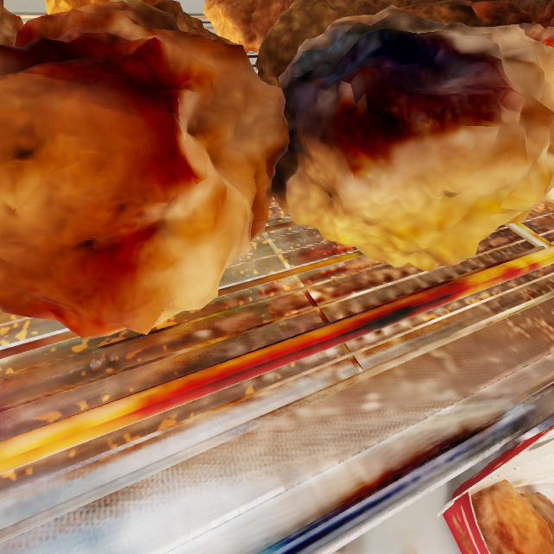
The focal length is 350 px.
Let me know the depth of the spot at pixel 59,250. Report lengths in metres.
0.059
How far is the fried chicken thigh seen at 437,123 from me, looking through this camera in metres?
0.087
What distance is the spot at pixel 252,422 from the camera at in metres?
0.206
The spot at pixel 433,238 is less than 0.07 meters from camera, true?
no
